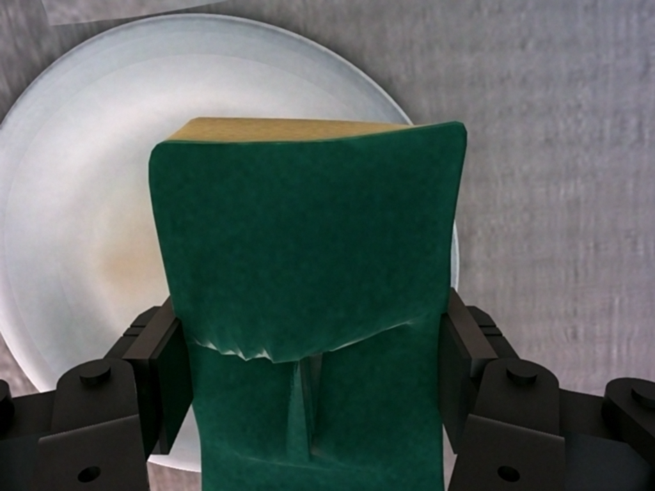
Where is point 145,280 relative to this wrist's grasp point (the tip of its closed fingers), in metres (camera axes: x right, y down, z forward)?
(-0.067, -0.007, 0.064)

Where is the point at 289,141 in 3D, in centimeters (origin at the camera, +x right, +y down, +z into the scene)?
(-0.7, -2.0, 9.3)

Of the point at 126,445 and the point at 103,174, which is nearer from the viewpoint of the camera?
the point at 126,445

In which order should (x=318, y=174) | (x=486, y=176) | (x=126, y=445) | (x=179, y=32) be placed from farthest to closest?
(x=486, y=176) > (x=179, y=32) > (x=318, y=174) > (x=126, y=445)

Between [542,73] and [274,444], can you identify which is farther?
[542,73]

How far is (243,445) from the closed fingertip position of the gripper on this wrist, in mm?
33

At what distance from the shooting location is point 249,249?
0.315 feet

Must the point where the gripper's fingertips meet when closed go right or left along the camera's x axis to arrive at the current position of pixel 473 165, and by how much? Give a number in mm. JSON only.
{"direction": "right", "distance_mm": 55}

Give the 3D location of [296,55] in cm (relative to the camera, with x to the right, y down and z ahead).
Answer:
(-1.0, -6.0, 15.5)

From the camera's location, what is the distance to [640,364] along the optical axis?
7.83 inches

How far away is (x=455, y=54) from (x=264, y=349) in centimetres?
12.0

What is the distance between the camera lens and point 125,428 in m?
0.065

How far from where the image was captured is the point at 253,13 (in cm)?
16.3

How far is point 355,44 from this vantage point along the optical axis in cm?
16.4

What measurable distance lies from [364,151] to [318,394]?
0.056 meters

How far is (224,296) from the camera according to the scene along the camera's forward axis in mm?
99

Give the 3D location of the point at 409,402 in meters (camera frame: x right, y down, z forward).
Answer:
(0.019, 0.036, 0.113)

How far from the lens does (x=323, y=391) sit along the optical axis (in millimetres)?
113

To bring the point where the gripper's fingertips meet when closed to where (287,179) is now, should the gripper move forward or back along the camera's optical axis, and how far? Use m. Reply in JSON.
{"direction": "back", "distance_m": 0.034}

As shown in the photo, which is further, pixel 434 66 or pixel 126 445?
pixel 434 66

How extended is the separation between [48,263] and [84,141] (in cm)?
5.0

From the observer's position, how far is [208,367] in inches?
4.50

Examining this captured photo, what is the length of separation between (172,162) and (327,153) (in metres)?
0.030

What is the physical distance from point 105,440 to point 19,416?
31 millimetres

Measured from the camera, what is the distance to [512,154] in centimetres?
17.5

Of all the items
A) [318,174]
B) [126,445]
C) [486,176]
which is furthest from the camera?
[486,176]
